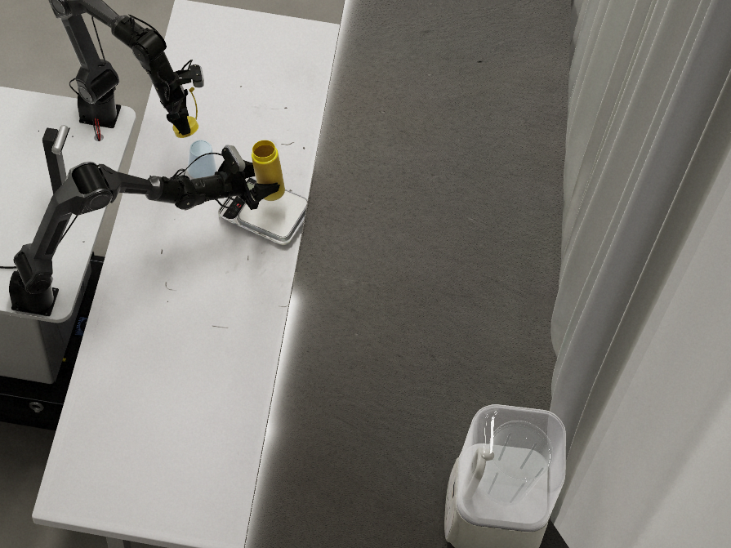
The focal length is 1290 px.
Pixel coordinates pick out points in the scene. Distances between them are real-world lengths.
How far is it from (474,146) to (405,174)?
0.20 meters

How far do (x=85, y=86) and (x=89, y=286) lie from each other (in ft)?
2.58

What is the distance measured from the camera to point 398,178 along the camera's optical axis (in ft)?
10.53

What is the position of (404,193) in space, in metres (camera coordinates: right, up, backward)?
(0.097, 0.200, -3.183)

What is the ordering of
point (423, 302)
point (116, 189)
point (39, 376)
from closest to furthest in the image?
point (116, 189) → point (423, 302) → point (39, 376)

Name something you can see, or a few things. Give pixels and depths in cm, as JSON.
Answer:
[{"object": "yellow squeeze bottle", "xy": [272, 167], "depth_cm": 301.9}, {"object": "white appliance", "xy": [498, 468], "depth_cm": 237.4}]

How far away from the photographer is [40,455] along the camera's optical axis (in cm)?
362.7

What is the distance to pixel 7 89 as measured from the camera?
3.41m

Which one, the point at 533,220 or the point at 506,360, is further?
the point at 533,220

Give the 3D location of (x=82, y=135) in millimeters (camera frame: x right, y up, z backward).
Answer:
(-737, 360, -3340)

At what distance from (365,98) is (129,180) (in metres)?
0.77

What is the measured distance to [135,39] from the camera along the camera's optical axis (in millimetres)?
2961

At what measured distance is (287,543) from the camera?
2.65m

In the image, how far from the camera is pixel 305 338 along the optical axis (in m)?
2.93

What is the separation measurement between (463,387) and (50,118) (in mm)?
1330

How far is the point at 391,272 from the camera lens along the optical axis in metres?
3.05

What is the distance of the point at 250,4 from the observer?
15.416ft

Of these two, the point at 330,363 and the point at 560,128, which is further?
the point at 560,128
